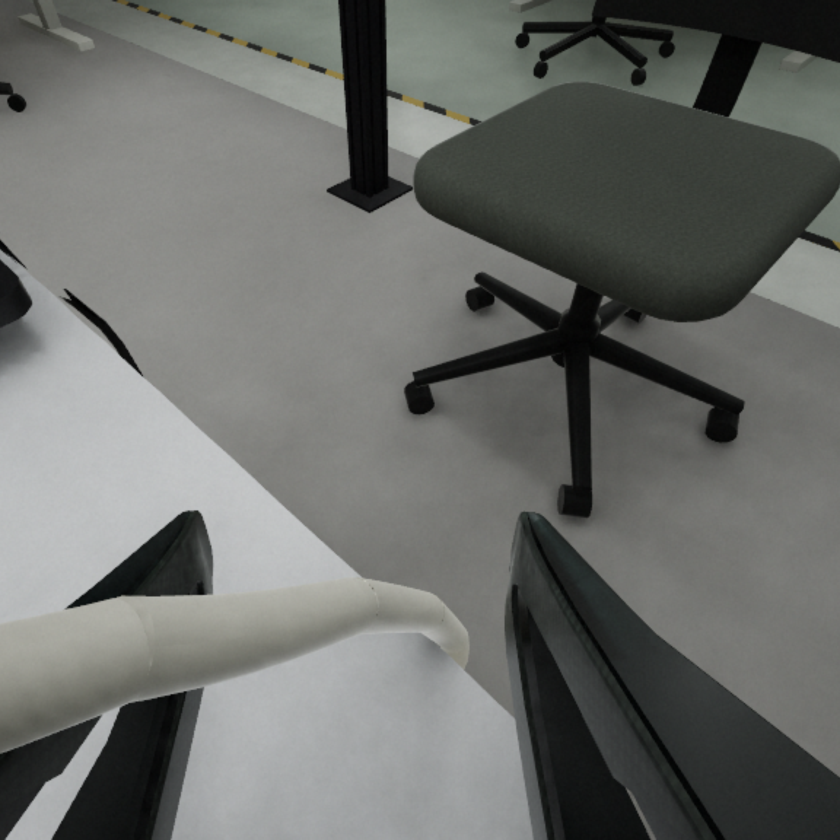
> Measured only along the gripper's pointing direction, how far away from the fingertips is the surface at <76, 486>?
0.065 m
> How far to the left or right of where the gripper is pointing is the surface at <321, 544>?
0.014 m left
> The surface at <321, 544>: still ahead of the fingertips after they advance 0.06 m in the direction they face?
no
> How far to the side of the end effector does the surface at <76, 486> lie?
0.094 m left
